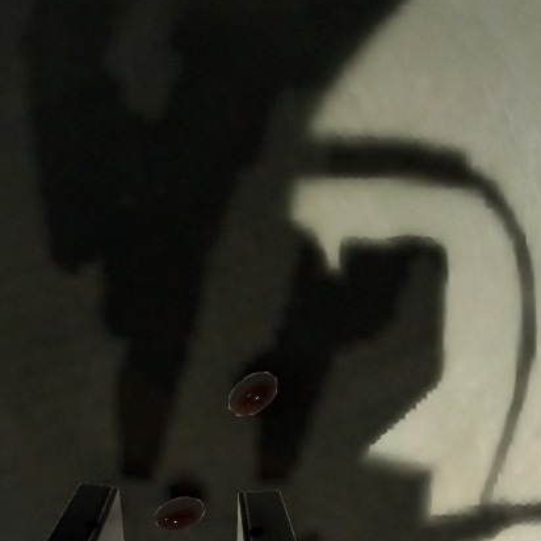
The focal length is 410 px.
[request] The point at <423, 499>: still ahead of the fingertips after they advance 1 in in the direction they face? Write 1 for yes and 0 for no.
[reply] 0
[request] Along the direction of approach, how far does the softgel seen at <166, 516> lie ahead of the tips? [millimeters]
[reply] 7 mm
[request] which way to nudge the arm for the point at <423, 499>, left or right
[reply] right
